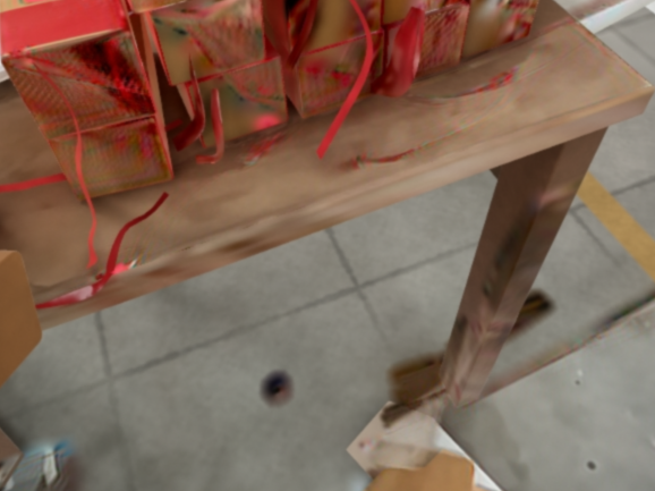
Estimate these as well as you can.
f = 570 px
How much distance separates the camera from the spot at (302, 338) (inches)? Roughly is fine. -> ~49 inches
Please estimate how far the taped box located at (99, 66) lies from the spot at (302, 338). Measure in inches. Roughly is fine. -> ~37 inches
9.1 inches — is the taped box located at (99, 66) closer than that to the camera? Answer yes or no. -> No
